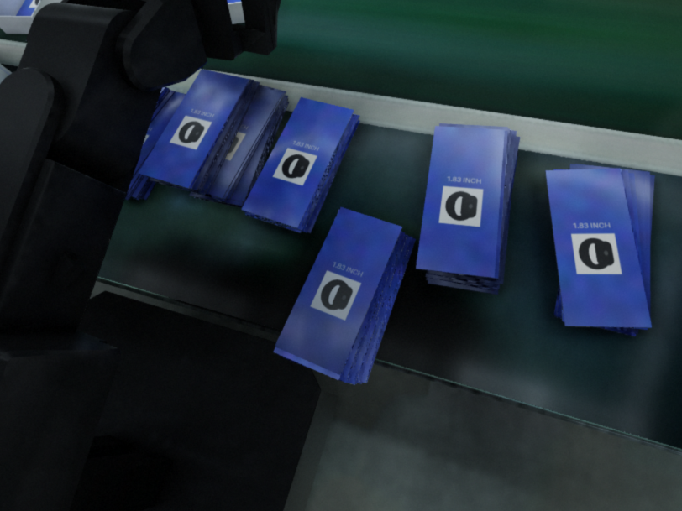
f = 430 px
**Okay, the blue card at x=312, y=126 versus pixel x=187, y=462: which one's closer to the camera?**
blue card at x=312, y=126

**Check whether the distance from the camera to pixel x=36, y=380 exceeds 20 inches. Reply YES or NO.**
NO

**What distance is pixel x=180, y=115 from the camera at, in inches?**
17.7

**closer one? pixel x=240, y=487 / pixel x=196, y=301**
pixel x=196, y=301

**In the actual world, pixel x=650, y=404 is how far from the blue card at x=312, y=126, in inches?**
14.7

